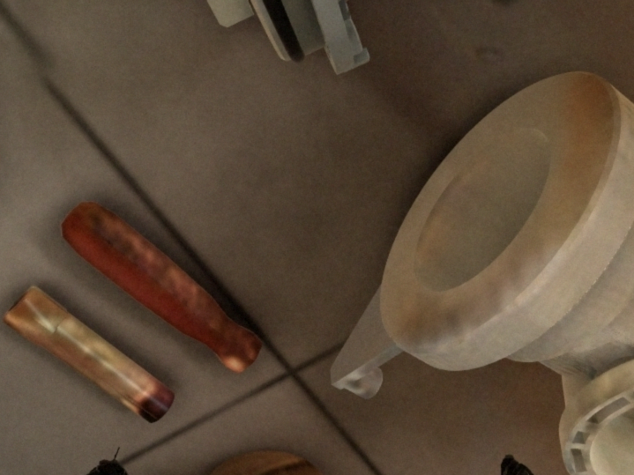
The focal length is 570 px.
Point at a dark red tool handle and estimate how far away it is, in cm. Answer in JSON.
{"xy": [108, 247], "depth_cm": 18.6}
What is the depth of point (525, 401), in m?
0.26
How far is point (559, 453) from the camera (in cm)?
28.2
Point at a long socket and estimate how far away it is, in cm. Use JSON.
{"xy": [97, 357], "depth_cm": 21.5}
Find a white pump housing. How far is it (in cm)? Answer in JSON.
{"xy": [479, 278], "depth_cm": 13.6}
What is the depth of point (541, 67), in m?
0.19
